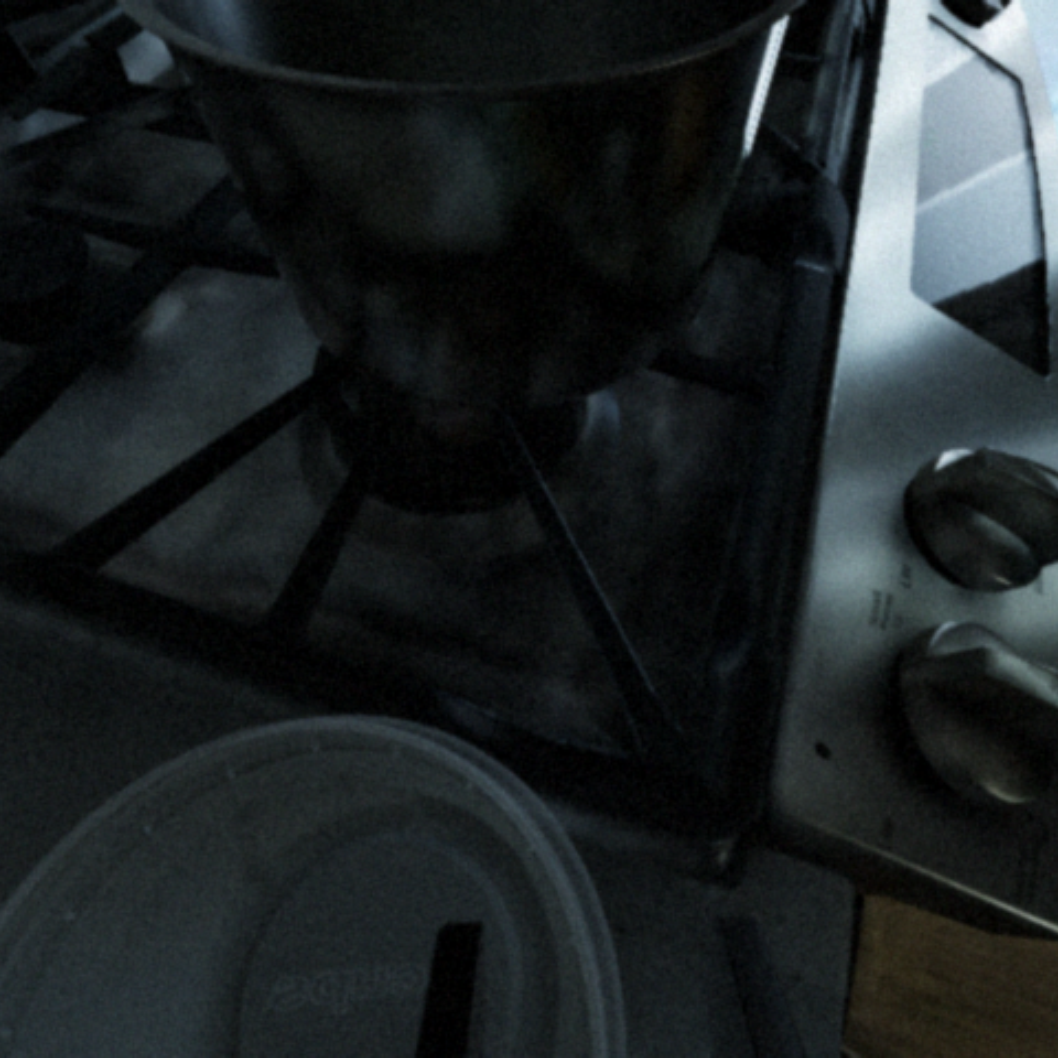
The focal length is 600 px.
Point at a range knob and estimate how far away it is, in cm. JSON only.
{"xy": [981, 713], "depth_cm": 16.7}
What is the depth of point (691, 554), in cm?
22.6
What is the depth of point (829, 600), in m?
0.186
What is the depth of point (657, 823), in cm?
17.0
